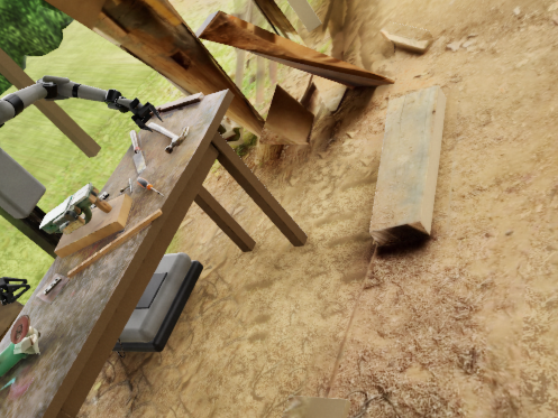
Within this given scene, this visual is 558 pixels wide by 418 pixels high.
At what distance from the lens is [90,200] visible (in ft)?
8.154

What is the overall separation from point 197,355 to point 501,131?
1648 mm

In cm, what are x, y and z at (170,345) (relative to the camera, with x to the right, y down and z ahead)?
(-50.6, 63.7, 322.2)

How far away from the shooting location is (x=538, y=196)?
2538 millimetres

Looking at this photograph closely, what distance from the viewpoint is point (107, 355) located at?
2.287 meters

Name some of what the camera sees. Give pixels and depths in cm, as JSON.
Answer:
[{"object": "grey wooden beam", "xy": [420, 112], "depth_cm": 314.3}, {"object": "brown wooden slab", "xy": [285, 49], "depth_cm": 338.5}, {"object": "green angle grinder", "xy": [24, 331], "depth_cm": 222.9}, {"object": "green electric planer", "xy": [60, 215], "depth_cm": 254.8}, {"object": "tall brown plank", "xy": [131, 16], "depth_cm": 308.5}]

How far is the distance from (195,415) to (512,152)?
167.9 cm

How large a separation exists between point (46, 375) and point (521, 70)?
2.352 m

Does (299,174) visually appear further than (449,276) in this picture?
Yes

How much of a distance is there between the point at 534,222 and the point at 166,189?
4.439 ft

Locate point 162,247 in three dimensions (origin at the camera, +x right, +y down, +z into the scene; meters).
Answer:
(-0.425, 0.139, 2.515)

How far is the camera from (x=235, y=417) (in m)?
2.688

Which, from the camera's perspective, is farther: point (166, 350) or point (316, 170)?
point (316, 170)

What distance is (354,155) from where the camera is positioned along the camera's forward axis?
3390mm

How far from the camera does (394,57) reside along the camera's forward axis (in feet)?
12.422

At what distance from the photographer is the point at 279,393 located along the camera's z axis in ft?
8.653

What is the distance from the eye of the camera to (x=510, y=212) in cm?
256.7

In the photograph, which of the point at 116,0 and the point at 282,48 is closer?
the point at 116,0
